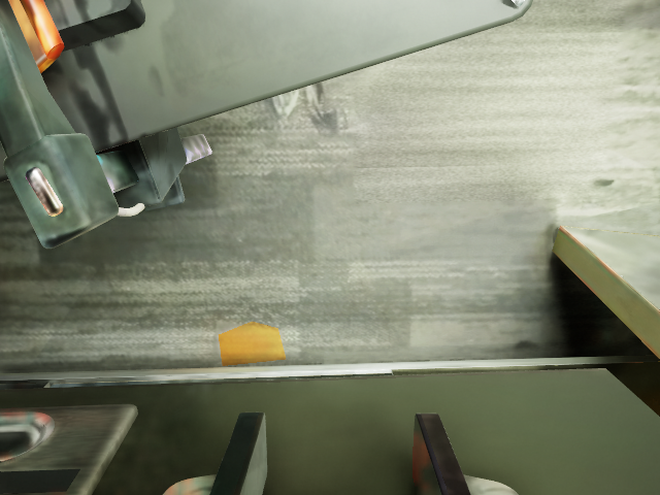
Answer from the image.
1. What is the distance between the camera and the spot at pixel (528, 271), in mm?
1026 mm
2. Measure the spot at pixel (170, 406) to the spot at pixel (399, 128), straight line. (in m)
0.825 m
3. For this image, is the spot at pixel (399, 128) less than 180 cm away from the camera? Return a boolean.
true
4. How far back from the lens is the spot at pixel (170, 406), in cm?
19.3 cm
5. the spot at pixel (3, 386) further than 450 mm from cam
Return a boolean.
true
